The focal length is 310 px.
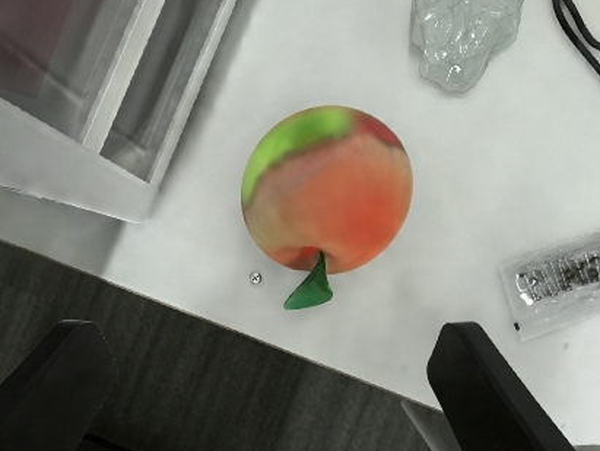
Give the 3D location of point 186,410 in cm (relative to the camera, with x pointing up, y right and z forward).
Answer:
(-58.4, -35.6, 90.8)

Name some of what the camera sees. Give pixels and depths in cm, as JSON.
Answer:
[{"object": "crumpled clear plastic bag", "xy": [463, 15], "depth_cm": 18.0}, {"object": "peach", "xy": [335, 165], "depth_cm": 11.4}]

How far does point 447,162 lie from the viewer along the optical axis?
0.190m

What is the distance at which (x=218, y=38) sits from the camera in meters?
0.197

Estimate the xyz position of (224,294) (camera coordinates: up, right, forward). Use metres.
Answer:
(-0.041, -0.044, 0.178)

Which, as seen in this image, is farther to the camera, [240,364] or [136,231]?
[240,364]

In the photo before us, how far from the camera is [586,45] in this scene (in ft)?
0.660

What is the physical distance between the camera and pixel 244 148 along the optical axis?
0.191 m

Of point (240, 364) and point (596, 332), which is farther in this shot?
point (240, 364)

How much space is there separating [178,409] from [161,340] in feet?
0.723

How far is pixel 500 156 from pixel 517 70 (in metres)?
0.052

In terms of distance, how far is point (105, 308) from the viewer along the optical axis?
3.125 feet

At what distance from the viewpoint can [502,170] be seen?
19.0 cm

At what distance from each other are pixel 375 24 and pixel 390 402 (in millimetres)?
1007

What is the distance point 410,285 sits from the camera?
180 millimetres

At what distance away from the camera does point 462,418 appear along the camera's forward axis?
0.214 feet

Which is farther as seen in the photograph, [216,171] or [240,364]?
[240,364]

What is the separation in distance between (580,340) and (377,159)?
0.169 metres
